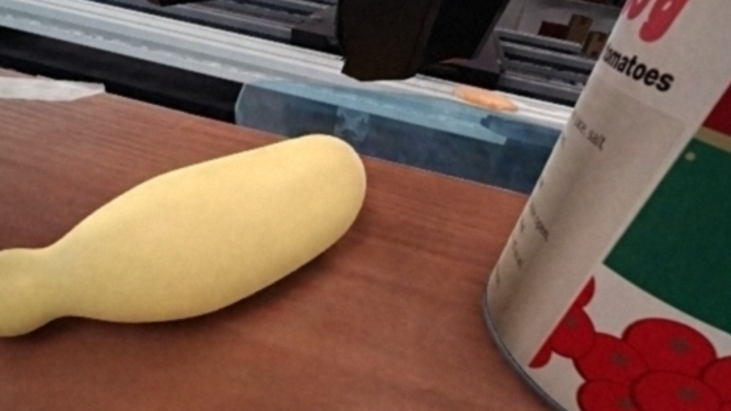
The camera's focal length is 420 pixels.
the banana seen at (166, 237) camera depth ... 68 millimeters
additional distance the spot at (471, 301) beyond the spot at (15, 297) ... 44 millimeters
z offset the spot at (521, 53) from the spot at (180, 322) ... 335 millimeters
